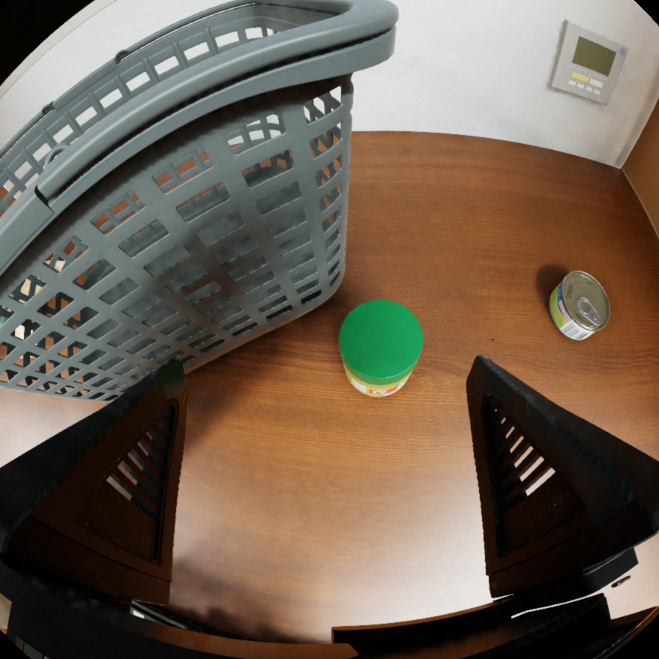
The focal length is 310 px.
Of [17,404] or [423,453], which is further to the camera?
[17,404]

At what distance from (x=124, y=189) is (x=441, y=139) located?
507mm

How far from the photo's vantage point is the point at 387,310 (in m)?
0.238

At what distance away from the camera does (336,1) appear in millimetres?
95

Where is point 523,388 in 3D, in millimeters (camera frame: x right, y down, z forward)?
(54, 17, 73)

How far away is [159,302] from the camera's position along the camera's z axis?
0.584ft

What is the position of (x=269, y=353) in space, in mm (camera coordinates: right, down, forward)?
(-65, 26, 329)

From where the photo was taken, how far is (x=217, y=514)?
26.9 cm

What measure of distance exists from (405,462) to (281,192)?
360 mm

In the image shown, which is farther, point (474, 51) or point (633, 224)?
point (633, 224)

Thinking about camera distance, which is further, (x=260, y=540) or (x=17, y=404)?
(x=17, y=404)

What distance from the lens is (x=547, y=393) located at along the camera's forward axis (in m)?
0.270

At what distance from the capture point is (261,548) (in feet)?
0.826

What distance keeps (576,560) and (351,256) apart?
353 millimetres

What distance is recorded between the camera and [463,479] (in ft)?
0.836

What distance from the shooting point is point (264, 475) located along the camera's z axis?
0.281m

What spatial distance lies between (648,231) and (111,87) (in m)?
0.821
